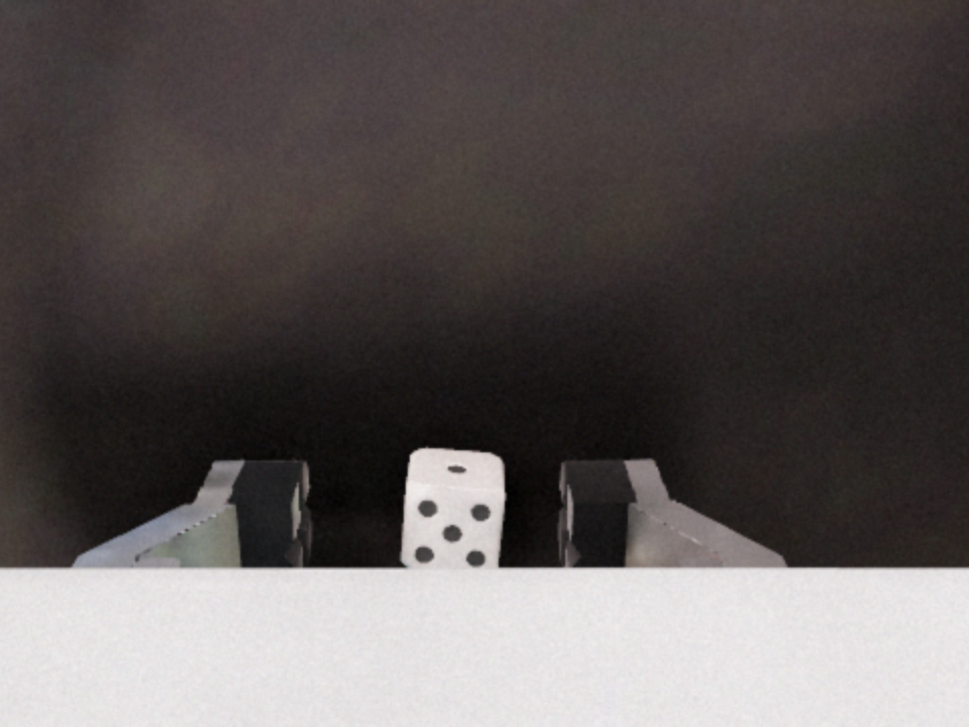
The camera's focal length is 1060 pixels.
Query: gripper axis vs the spot at x=439, y=239: inside 30 mm?
Result: no
Query: Along the gripper's pointing direction, how far is the fingertip plane from the spot at x=439, y=239 (millimetres)?
Result: 10 mm
